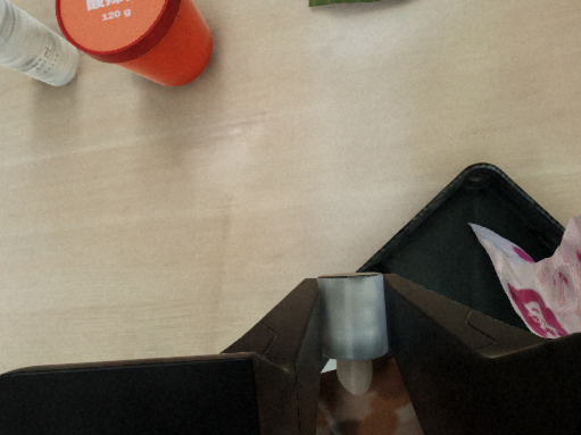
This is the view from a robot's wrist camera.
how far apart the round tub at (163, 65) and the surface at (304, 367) Looks like 369 mm.
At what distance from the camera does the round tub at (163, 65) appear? Looks like 366 mm.
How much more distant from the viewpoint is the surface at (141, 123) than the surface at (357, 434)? Estimated 340 mm.
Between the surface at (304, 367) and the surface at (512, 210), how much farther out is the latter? I'd say 241 mm.
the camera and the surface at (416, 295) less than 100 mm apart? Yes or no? Yes.
